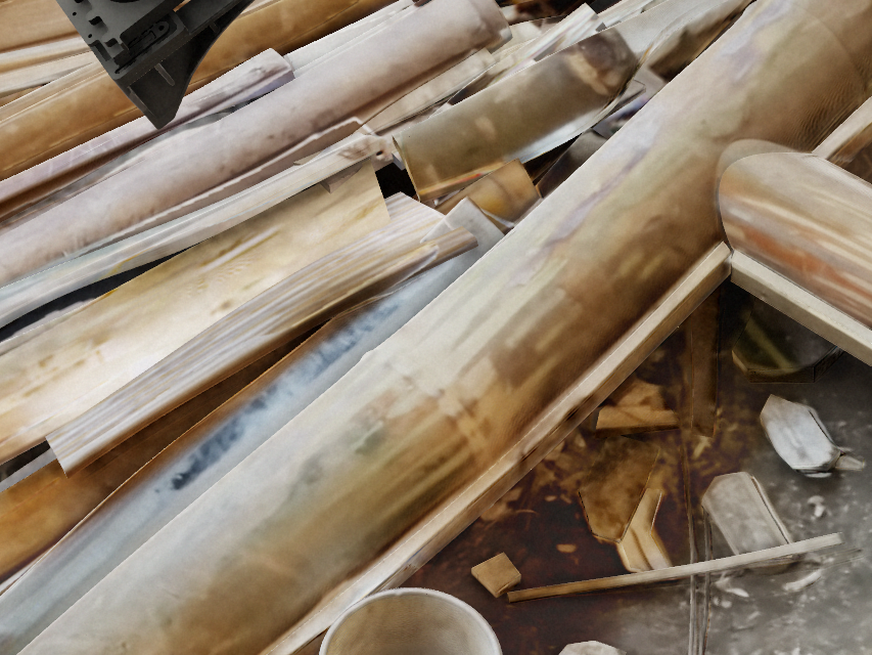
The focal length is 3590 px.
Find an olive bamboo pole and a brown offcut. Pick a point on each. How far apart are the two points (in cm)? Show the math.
Olive bamboo pole: at (568, 75), depth ≈ 215.6 cm
Brown offcut: at (638, 418), depth ≈ 214.1 cm
Offset in the image plane ≈ 20.9 cm
Depth offset = 215.6 - 214.1 = 1.5 cm
Distance = √(offset in the image plane² + depth offset²) = √(20.9² + 1.5²) = 21.0 cm
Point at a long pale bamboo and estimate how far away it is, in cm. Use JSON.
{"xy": [389, 56], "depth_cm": 217.4}
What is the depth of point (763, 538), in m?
2.086
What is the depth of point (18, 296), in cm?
210.5
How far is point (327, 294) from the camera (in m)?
2.089
